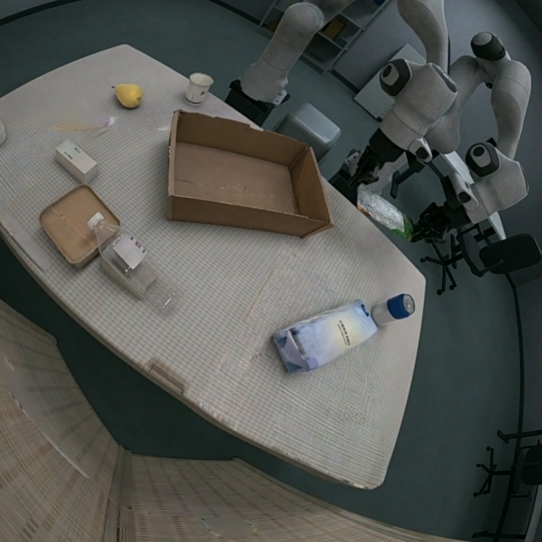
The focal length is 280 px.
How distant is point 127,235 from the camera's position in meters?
0.38

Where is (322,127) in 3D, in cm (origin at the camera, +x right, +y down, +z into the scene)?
(19.5, -54.0, 93.1)

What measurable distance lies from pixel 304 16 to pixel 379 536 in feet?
4.03

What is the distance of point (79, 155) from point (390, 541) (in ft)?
3.25

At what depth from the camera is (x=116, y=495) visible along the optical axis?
406 mm

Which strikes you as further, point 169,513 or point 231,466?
point 231,466

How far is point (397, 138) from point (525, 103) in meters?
0.45

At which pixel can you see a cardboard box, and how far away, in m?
[217, 160], 0.653 m

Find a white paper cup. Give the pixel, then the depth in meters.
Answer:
(199, 84), 0.621 meters

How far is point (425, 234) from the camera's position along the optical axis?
0.60 m

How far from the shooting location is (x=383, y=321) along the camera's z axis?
2.265 feet

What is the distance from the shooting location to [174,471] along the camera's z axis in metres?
0.72

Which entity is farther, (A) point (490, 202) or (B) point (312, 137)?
(B) point (312, 137)

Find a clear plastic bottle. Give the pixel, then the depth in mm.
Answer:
(144, 267), 391 mm

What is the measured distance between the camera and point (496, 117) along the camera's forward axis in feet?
1.58

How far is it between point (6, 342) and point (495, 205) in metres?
1.08

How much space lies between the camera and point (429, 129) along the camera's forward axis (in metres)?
0.65

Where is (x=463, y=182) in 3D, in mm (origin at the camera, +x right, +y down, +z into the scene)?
(430, -197, 487)

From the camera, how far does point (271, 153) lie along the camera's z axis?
0.71 meters

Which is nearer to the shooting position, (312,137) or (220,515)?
(220,515)
